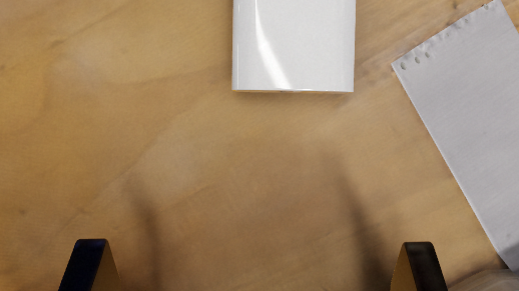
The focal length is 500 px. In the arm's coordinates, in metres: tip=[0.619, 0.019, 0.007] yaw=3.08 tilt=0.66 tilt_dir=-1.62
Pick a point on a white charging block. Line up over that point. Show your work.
White charging block: pixel (307, 35)
Spot straight below the gripper: (258, 195)
Offset right in the picture: about 0.017 m
Offset up in the picture: about 0.057 m
Picture right, in the arm's axes = (cos(yaw), sin(yaw)) = (cos(3.08), sin(3.08)) = (-0.998, 0.062)
Picture up, in the arm's axes = (-sin(yaw), cos(yaw)) = (-0.062, -0.998)
Move = offset right * picture right + offset up * picture up = 0.017 * (-0.998, 0.062) + 0.057 * (-0.062, -0.998) = (-0.021, -0.056) m
New position = tip + move = (0.619, 0.019) + (-0.021, -0.056) = (0.598, -0.037) m
Distance to move = sqrt((-0.021)^2 + (-0.056)^2) = 0.060 m
Lined up before moving (within 0.02 m)? 0.060 >= 0.02, so no
